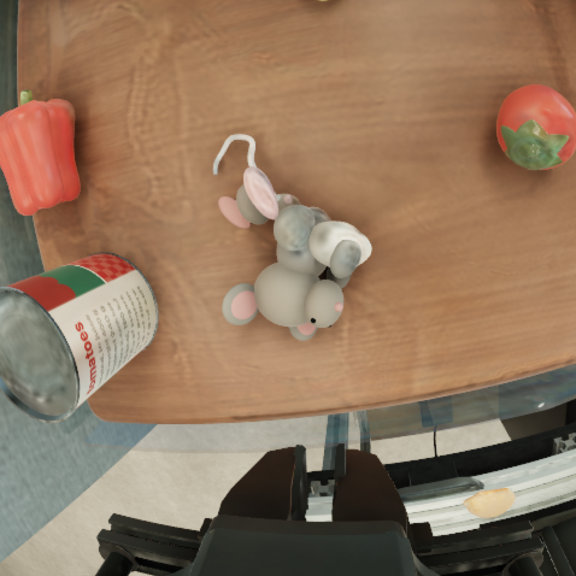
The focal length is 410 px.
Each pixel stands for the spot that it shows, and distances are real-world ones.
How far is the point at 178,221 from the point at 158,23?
0.109 meters

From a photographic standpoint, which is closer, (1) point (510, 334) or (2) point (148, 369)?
(1) point (510, 334)

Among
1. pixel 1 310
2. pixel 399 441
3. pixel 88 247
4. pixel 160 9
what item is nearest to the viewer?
pixel 1 310

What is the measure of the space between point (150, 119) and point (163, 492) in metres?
1.265

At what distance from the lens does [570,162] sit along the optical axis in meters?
0.169

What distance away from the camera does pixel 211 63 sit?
0.605 feet

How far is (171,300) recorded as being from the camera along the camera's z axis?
0.734 ft

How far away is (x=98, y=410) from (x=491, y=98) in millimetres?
304

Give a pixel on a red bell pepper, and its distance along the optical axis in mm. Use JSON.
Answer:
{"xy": [39, 133], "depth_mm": 173}

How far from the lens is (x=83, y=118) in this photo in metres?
0.203

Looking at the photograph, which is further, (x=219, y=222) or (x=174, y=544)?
(x=219, y=222)

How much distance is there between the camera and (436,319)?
20.3 cm

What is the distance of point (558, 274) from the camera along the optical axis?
0.186 metres

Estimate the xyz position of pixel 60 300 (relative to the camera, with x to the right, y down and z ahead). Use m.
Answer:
(-0.096, 0.009, 0.158)

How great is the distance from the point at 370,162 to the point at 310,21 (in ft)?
0.255

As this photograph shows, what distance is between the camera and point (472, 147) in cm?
17.6

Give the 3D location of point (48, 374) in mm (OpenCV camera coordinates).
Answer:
(-105, 41, 160)

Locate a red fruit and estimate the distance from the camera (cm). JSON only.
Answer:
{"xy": [530, 142], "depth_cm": 14.2}

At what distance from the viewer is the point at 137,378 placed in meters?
0.243
